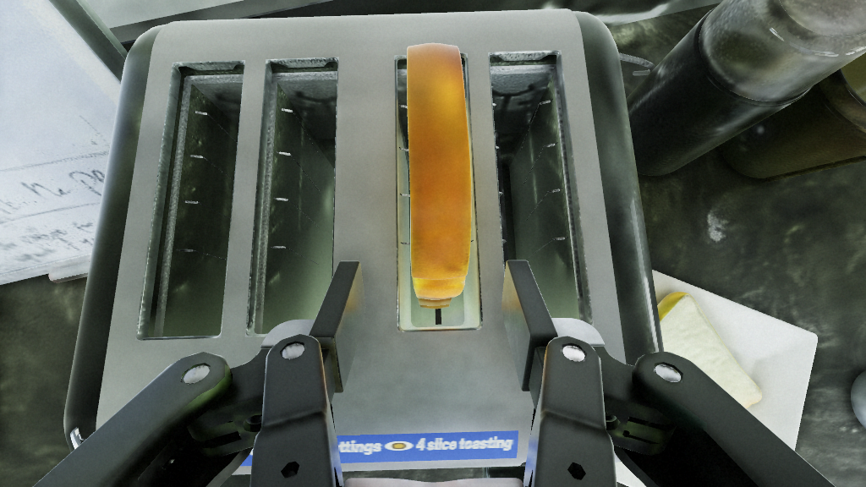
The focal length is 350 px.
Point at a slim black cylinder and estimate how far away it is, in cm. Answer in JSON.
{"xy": [695, 117], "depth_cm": 26.8}
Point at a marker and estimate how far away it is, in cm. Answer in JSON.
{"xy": [61, 274], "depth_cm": 33.3}
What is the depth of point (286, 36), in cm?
18.2
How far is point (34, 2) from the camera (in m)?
0.19
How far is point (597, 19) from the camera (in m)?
0.19
